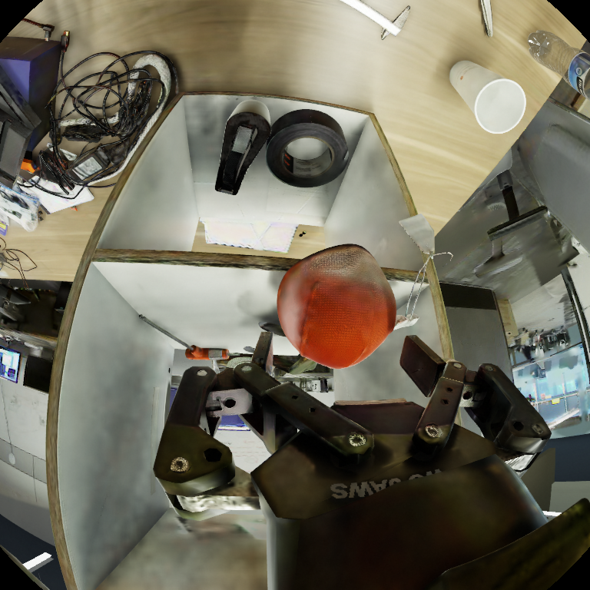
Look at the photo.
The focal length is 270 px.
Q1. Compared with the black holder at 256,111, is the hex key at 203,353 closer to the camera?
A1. No.

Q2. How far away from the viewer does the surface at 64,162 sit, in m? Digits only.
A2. 0.345

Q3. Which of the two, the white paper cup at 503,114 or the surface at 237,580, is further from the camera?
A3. white paper cup at 503,114

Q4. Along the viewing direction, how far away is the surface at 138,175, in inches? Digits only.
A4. 9.2

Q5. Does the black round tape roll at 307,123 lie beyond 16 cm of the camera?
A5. Yes.

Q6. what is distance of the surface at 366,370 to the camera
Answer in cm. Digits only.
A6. 32.9

